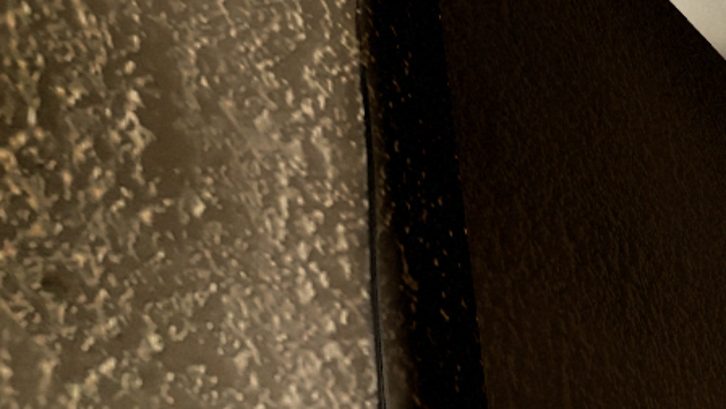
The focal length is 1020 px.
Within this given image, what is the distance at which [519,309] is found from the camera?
1.304 feet

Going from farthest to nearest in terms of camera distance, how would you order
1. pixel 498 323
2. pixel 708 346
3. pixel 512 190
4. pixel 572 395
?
pixel 708 346 > pixel 512 190 > pixel 572 395 > pixel 498 323

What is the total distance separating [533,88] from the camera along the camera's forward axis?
0.49 meters

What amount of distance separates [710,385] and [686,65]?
0.27 m

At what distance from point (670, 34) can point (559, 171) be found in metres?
0.28

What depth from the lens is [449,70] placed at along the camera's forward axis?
0.43 metres

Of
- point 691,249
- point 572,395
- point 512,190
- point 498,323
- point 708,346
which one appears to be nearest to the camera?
point 498,323

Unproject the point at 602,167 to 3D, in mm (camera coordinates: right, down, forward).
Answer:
(122, -19, 521)

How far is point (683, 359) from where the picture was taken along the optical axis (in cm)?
51.0

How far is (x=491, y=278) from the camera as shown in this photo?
390 mm

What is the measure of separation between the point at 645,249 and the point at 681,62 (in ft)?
0.76

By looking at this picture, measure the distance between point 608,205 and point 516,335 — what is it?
14.6cm

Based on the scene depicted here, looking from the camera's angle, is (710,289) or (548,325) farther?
(710,289)

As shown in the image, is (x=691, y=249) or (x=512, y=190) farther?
(x=691, y=249)

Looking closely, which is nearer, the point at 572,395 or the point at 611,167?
the point at 572,395

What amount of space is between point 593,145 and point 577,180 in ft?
0.14

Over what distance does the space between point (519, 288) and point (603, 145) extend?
0.16 metres

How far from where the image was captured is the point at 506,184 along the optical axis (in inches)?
16.91

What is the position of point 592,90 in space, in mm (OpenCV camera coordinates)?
(124, -62, 552)

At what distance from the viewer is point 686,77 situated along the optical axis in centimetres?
70.6

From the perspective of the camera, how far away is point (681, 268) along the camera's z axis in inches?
21.92

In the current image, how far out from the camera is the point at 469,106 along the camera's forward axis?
43.0 cm

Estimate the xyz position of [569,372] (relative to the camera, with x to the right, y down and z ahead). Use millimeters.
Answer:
(84, 68, 410)
